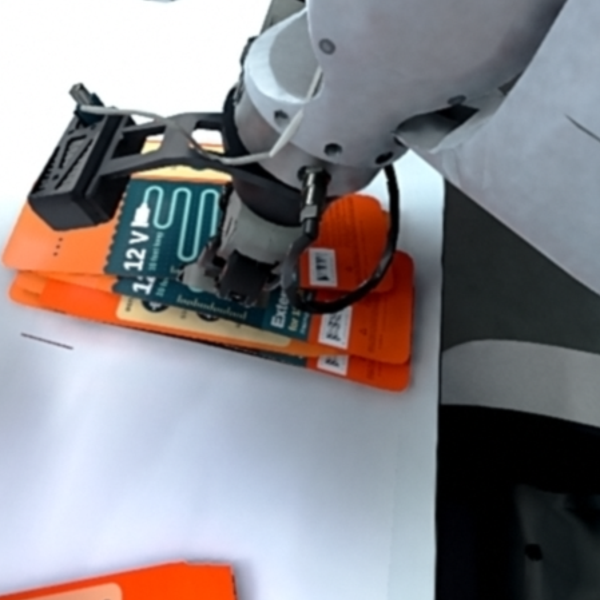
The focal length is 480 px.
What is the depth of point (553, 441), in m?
0.69
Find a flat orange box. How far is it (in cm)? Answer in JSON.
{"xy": [52, 295], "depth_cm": 35.7}
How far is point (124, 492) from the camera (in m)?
0.29
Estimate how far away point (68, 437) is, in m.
0.31
